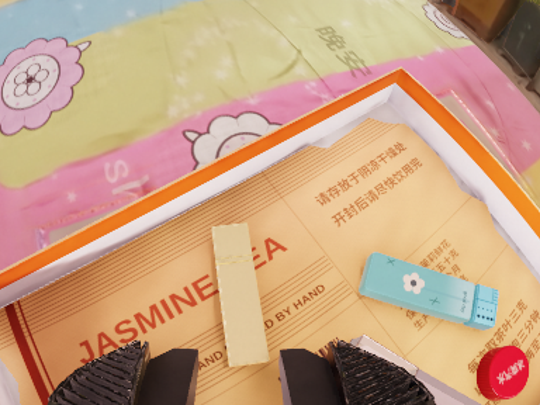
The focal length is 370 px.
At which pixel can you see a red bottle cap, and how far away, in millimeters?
(501,364), 161 millimeters

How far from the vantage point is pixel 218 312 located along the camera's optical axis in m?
0.179

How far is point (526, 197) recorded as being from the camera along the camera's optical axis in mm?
189

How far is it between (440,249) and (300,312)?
0.091 m

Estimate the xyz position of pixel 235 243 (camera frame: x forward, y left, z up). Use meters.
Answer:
(0.177, 0.016, -0.020)

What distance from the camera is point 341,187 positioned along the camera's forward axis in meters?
0.217

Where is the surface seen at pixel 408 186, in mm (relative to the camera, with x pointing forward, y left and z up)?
(221, -86, 8)

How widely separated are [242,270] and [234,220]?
0.127 ft

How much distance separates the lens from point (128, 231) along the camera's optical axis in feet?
0.605

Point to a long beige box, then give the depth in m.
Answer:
[235,234], 0.179 m

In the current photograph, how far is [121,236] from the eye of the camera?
18.5 centimetres

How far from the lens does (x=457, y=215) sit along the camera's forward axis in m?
0.215

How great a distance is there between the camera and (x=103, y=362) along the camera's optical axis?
0.103 m

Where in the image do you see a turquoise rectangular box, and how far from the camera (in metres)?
(440,291), 0.180 metres

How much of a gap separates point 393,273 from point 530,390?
0.121 metres

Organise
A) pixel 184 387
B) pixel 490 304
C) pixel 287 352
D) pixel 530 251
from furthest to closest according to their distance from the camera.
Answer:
1. pixel 530 251
2. pixel 490 304
3. pixel 287 352
4. pixel 184 387

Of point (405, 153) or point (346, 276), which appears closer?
point (346, 276)

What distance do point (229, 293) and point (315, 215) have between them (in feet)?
0.225

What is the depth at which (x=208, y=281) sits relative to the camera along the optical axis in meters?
0.186

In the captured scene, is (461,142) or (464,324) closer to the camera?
(464,324)
